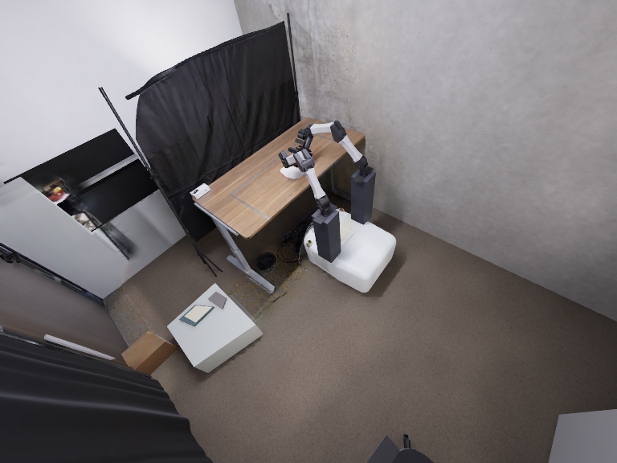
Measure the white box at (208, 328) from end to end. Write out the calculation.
Physical size ≈ 55.4 cm
Edges: (189, 306), (233, 355)
Size in pixels = √((233 − 189)² + (355 − 306)²) = 66 px
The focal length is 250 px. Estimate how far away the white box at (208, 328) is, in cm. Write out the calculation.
Distance = focal length × physical size ÷ size in pixels = 250 × 55.4 ÷ 66 = 209.8 cm
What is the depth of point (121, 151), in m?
2.19
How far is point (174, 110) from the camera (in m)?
1.75
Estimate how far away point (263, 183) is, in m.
2.06
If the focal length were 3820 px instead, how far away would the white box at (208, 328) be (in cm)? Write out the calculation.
Distance = focal length × physical size ÷ size in pixels = 3820 × 55.4 ÷ 66 = 3206.5 cm
